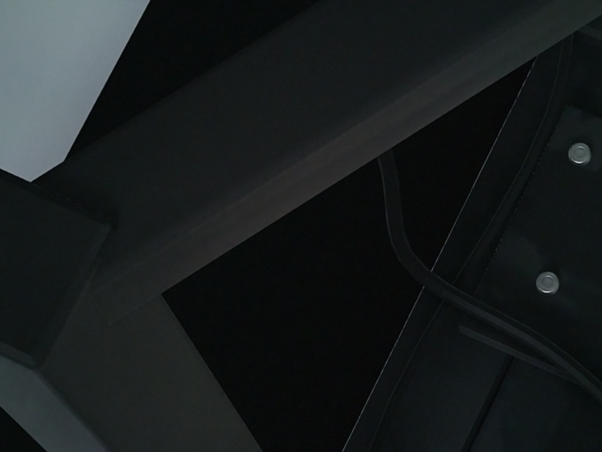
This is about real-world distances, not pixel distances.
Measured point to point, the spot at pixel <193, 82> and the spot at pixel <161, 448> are 10.5cm apart.
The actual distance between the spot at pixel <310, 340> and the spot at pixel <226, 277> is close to 5.6cm.
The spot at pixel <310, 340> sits 125.3cm from the camera.
